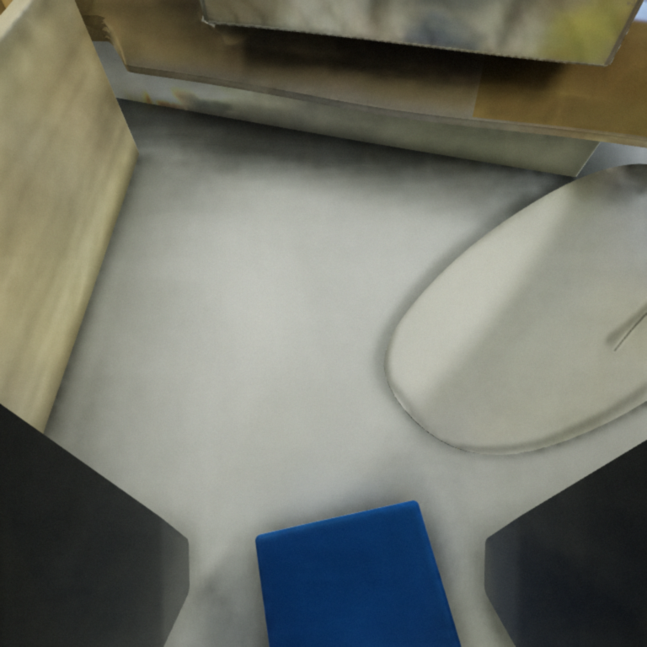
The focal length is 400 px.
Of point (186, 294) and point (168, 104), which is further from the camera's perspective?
point (168, 104)

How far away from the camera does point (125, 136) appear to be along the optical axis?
0.15 m

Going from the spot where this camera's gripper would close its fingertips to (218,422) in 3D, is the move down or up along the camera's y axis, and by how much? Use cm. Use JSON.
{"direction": "up", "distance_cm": 2.4}

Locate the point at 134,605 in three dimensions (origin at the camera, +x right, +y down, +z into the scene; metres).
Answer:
(-0.029, 0.044, 0.061)

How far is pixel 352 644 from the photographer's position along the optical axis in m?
0.07

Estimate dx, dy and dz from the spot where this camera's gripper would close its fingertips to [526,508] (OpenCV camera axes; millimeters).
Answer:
(49, -4, 16)

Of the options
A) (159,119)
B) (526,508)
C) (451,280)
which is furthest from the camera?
(159,119)

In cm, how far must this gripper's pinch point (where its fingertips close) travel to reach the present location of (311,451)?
2.8

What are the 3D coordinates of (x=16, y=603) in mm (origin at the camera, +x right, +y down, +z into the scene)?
(-31, 28, 39)

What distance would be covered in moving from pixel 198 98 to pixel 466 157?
11.9cm

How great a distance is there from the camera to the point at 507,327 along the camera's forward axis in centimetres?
11.9

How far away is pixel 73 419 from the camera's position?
109mm

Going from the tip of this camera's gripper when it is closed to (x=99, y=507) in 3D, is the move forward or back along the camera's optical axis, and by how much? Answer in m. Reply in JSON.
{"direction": "back", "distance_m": 0.032}

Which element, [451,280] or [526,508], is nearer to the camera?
[526,508]

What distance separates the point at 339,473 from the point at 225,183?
11.7 centimetres

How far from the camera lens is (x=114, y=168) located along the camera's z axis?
5.67 inches

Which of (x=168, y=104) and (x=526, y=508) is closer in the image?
(x=526, y=508)

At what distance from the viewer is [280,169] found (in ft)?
0.53

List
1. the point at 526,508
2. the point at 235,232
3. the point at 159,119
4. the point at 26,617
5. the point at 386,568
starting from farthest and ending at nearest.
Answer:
1. the point at 159,119
2. the point at 235,232
3. the point at 526,508
4. the point at 386,568
5. the point at 26,617

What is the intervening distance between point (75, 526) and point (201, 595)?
2.20 inches

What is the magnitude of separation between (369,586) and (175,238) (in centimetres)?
12.2

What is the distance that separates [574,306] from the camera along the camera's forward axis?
0.12m

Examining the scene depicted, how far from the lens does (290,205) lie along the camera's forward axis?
15.2cm

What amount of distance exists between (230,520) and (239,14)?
134mm

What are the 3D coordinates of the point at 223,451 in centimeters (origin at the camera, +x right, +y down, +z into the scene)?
(-2.7, 3.4, 10.6)

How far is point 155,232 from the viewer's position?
0.14 meters

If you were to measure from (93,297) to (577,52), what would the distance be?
154mm
